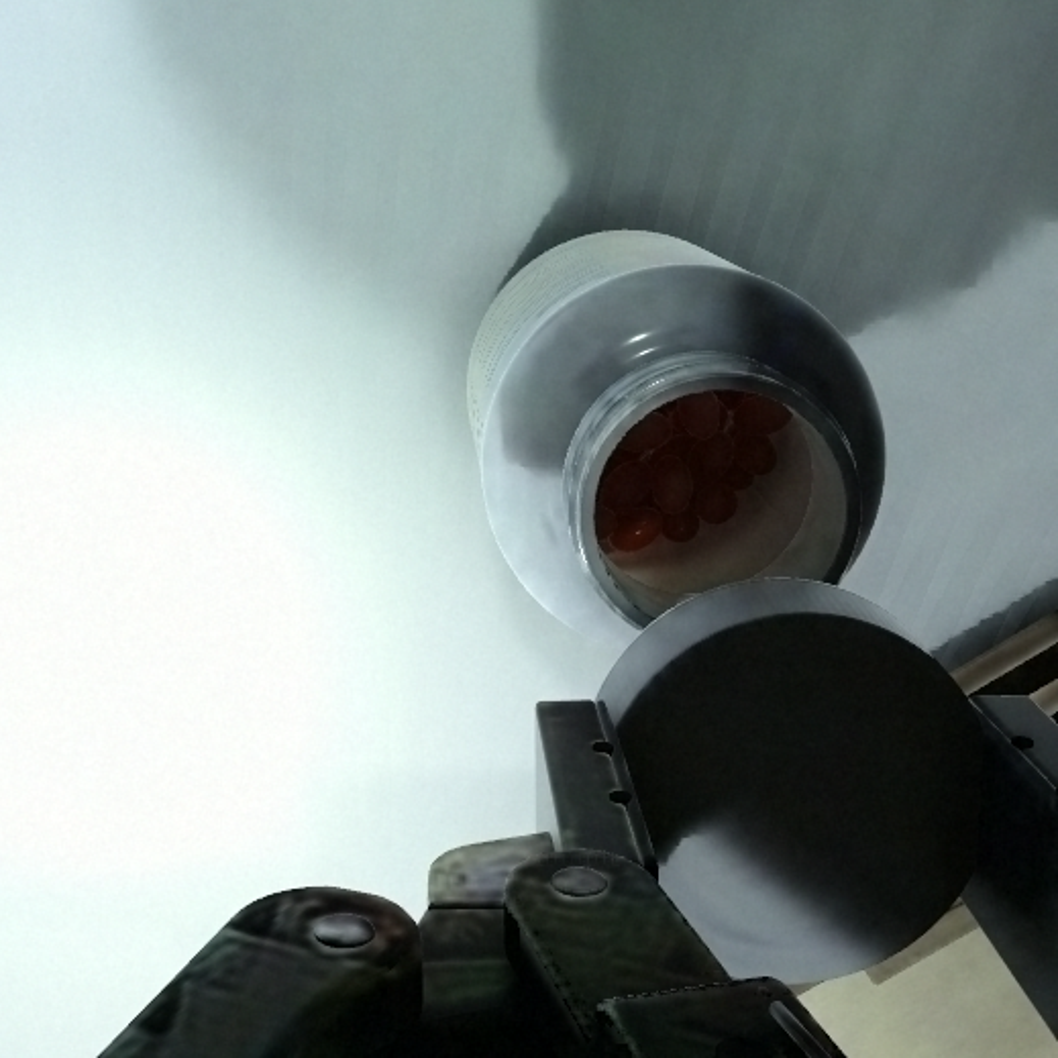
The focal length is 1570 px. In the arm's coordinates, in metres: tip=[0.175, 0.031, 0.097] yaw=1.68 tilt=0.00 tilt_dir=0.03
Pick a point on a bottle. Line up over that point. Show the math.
Bottle: at (677, 463)
Where the gripper would land: (688, 627)
Gap right in the image ≈ 0.007 m
Gap up in the image ≈ 0.010 m
Image right, in the arm's axes = (cos(yaw), sin(yaw)) = (cos(1.68), sin(1.68)) = (-0.109, 0.994)
Image up, in the arm's axes = (-sin(yaw), cos(yaw)) = (-0.994, -0.109)
Move = gap right · image right + gap up · image up = 0.007 · (-0.109, 0.994) + 0.010 · (-0.994, -0.109) = (-0.011, 0.006) m
Target = tip + move = (0.175, 0.031) + (-0.011, 0.006) = (0.164, 0.037) m
Length of the move = √((-0.011)² + 0.006²) = 0.013 m
Lined up already (within 0.02 m)? 0.013 < 0.02, so yes
